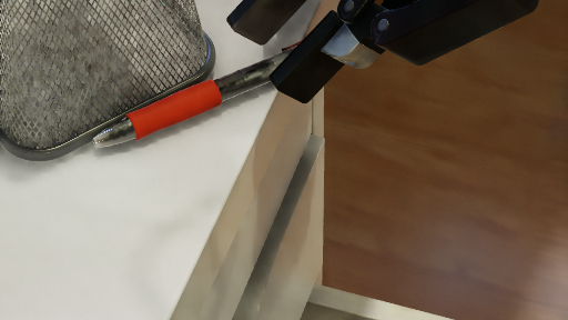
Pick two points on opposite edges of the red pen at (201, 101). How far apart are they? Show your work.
Physical size ≈ 1.2 cm
Opposite edges: (194, 84), (206, 112)
Size in the image = √((206 - 194)² + (112 - 84)²) = 30 px
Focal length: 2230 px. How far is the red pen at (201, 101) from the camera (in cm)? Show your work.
Depth = focal length · physical size / size in the image = 2230 · 1.2 / 30 = 89.2 cm
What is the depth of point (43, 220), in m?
0.867
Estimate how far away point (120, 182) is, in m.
0.878
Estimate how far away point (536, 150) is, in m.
1.842
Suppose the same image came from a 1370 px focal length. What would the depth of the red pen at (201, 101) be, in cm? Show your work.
Depth = focal length · physical size / size in the image = 1370 · 1.2 / 30 = 54.8 cm
